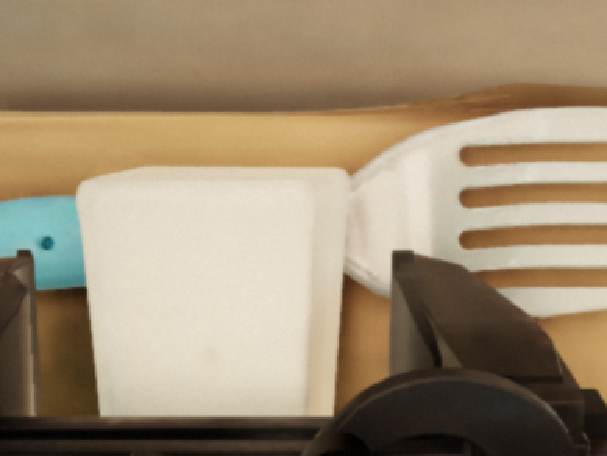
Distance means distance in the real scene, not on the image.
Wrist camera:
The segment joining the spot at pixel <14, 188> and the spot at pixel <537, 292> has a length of 9.3 centimetres.
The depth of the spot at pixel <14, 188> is 23.2 centimetres.
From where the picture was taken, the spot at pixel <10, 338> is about 16.0 centimetres away.
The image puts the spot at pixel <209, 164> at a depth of 22.9 centimetres.
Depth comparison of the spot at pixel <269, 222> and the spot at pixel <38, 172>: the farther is the spot at pixel <38, 172>.
